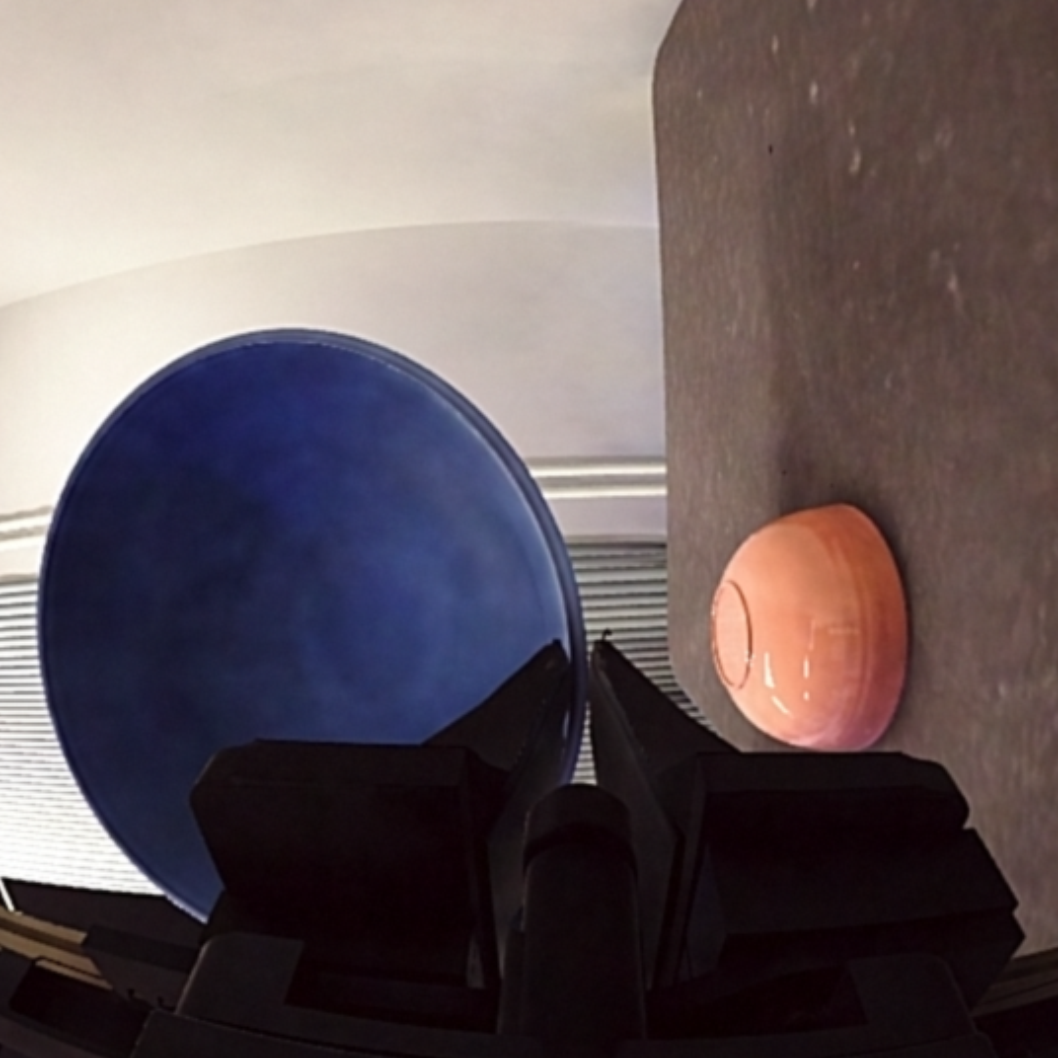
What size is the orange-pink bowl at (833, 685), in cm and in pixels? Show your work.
True span ≈ 13.1 cm
Opposite edges: (810, 509), (810, 747)
Apparent span = 747 − 509 = 238 px
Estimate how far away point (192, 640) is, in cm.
19.0
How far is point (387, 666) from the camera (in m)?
0.206
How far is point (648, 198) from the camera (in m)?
1.154
